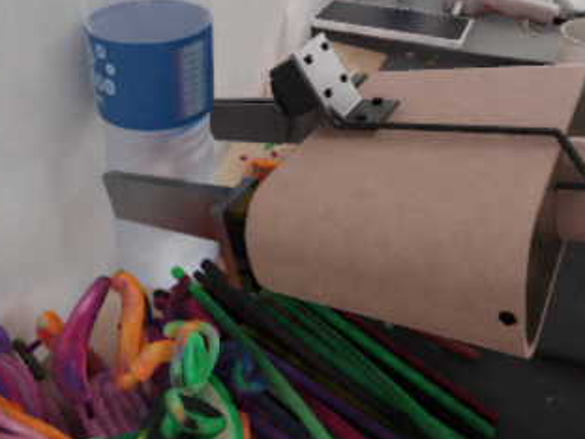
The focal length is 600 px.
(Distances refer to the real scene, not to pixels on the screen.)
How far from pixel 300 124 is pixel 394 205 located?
14.2cm

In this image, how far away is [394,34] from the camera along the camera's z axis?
2.117 ft

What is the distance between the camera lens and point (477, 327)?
0.193 metres

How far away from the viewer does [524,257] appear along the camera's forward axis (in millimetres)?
178

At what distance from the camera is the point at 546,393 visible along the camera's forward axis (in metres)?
0.324

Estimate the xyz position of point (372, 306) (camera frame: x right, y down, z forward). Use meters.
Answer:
(0.025, 0.029, 0.211)

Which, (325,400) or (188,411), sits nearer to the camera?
(188,411)

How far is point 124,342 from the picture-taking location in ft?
0.858

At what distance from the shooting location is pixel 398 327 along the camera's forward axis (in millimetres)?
350

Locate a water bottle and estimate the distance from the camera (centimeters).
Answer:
[152,126], 28.7 centimeters

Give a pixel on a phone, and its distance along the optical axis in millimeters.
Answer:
(368, 15), 680 millimeters

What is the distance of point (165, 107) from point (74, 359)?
0.123 m

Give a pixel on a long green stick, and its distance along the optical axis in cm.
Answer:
[300, 408], 26.1 cm

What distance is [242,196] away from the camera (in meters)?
0.235

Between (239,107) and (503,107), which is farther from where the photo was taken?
(239,107)

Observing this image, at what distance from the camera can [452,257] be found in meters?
0.187

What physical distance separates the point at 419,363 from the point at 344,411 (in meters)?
0.073

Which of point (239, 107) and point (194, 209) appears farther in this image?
point (239, 107)

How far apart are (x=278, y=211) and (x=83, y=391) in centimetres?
12.1

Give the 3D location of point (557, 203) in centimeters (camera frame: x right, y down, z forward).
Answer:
(8.9, -0.6, 22.2)
